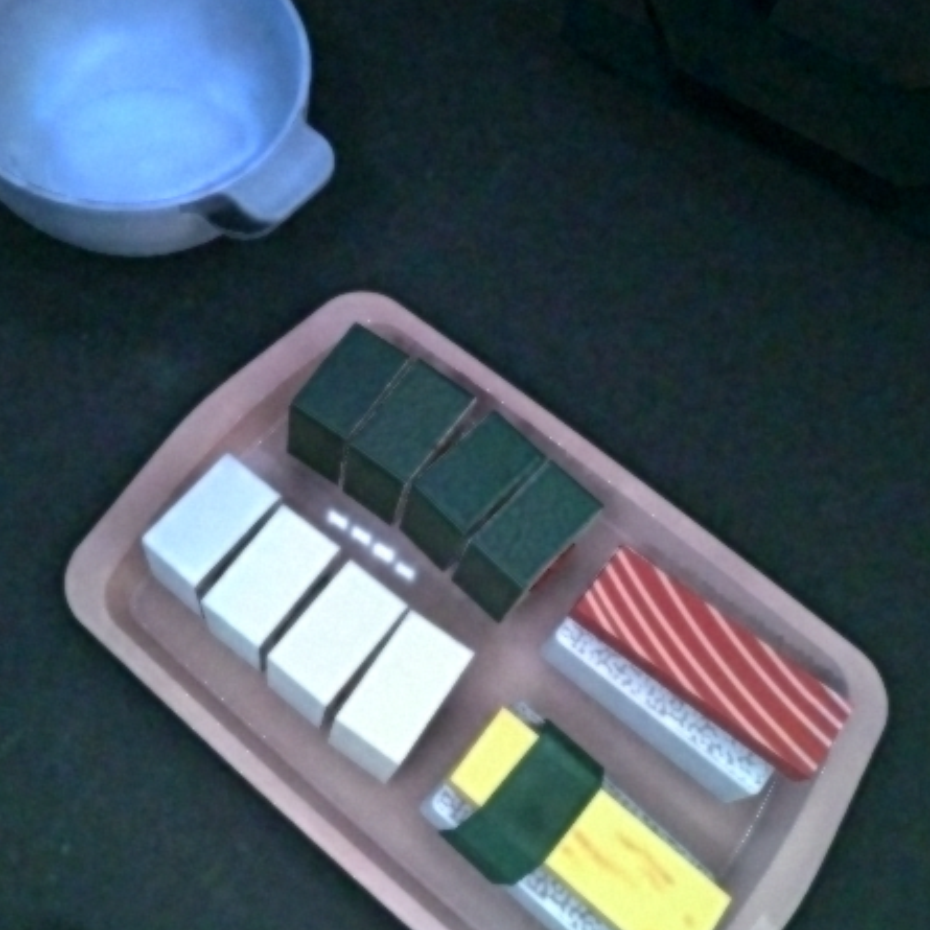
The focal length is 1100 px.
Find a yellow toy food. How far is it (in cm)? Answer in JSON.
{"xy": [628, 874], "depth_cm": 28.2}
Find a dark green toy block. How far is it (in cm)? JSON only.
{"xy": [552, 527], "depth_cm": 31.6}
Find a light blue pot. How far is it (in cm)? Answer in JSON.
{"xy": [113, 51], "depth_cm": 41.3}
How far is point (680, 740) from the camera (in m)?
0.311
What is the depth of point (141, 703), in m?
0.330
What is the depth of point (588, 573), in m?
0.350
